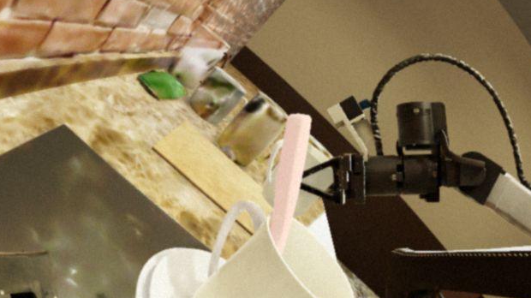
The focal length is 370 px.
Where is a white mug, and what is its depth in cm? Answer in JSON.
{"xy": [257, 295], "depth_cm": 21.2}
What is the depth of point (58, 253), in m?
0.363
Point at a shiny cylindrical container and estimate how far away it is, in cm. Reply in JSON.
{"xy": [227, 89], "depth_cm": 104.5}
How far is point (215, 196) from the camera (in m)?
0.744
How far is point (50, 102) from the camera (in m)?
0.576
